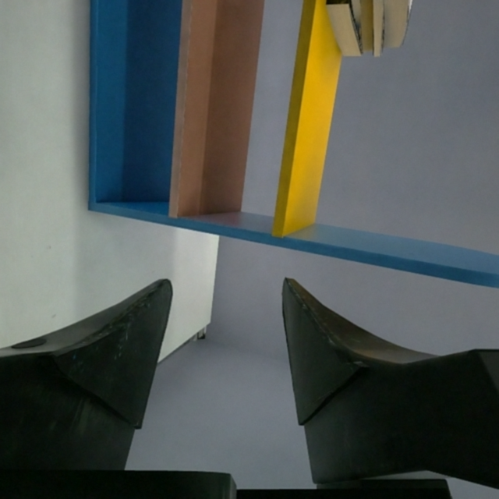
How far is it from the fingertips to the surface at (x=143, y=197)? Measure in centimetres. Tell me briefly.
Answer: Approximately 40.1 cm.
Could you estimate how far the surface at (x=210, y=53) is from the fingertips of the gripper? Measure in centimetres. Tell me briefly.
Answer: Something like 33.9 cm.
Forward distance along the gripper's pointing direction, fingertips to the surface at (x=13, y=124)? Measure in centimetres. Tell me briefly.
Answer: 21.9 cm ahead.
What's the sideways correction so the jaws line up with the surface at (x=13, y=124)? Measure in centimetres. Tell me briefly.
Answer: About 23.3 cm to the left, I think.
